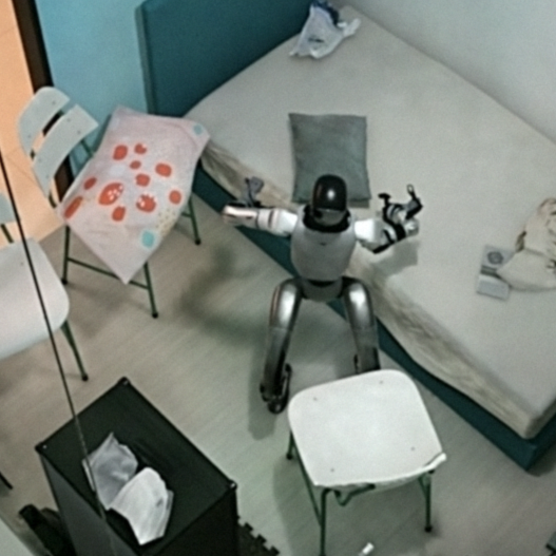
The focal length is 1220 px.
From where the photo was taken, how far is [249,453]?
172.00 inches

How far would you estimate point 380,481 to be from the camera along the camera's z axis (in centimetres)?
345.6

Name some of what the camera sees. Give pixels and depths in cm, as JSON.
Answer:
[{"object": "pink patterned pillow", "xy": [144, 174], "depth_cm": 439.2}, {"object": "grey pillow", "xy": [340, 153], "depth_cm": 438.1}, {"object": "white chair", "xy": [337, 433], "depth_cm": 394.4}, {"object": "crumpled white sheet", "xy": [155, 505], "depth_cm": 327.5}]

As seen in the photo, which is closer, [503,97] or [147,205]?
[147,205]

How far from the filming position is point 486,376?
13.450 feet

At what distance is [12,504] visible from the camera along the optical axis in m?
4.259

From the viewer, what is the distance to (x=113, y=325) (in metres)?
4.677

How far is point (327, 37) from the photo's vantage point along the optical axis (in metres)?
4.898

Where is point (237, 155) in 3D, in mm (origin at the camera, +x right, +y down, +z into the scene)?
(-152, -463, 4616)

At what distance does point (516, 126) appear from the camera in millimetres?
4705

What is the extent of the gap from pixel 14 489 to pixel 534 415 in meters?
1.809

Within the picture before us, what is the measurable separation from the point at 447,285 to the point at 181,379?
1.049 metres

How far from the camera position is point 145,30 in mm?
4445

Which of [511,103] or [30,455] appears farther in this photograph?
[511,103]

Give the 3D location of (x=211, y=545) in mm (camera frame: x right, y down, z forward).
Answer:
(-191, 771, 3531)

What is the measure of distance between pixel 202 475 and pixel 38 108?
1.604m

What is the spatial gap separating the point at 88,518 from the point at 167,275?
149.0 cm

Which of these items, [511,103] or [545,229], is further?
[511,103]
